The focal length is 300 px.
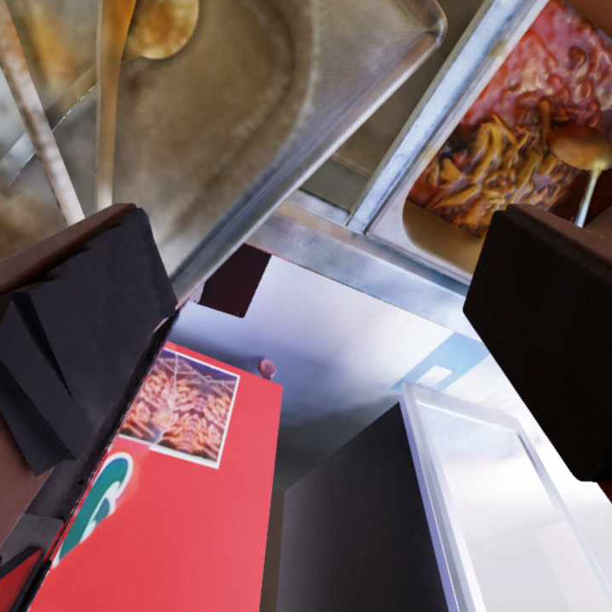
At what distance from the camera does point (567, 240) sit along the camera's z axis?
0.045m

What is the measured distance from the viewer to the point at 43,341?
0.126ft

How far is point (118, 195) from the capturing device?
0.814ft

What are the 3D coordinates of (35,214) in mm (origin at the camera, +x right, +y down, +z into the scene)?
(-251, -90, 259)

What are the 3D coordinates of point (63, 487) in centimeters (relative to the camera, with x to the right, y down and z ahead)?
(-35.0, 24.5, 47.6)

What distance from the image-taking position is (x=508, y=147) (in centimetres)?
31.4

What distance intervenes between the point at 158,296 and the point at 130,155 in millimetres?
232

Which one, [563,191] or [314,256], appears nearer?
[314,256]

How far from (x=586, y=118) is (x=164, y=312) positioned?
1.502 feet

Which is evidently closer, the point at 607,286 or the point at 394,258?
the point at 607,286

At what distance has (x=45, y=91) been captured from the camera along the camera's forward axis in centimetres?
19.4

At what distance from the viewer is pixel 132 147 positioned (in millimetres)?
222

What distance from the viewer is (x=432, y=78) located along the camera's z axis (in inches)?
12.06

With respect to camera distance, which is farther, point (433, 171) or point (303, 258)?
point (433, 171)

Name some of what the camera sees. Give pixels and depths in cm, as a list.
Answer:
- long ladle (584, 146): 27.6 cm

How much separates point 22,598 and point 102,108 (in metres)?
0.493

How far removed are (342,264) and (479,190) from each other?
19.7 centimetres

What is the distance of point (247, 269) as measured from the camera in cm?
84.7
